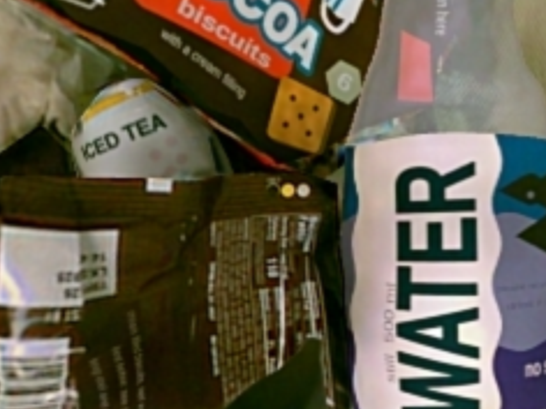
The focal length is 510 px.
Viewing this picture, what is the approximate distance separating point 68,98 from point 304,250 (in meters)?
0.095

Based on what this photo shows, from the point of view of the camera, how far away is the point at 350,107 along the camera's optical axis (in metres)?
0.181

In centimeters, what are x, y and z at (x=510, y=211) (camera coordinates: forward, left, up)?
(13.7, -6.9, -0.2)

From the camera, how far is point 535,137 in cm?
13.8

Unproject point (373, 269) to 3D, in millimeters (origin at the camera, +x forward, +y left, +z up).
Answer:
(154, -32, -20)

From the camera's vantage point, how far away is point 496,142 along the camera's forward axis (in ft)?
0.453

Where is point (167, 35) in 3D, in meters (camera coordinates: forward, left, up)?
(0.150, 0.028, 0.047)

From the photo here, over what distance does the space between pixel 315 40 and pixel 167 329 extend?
10.6 cm

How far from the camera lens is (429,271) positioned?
5.63 inches

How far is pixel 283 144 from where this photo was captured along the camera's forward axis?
17.9 cm

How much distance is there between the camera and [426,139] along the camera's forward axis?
5.66 inches

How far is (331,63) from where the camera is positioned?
6.98 inches

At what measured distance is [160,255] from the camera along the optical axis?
0.503 feet

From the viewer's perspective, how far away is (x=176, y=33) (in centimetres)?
15.0

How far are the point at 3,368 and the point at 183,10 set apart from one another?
0.340 ft
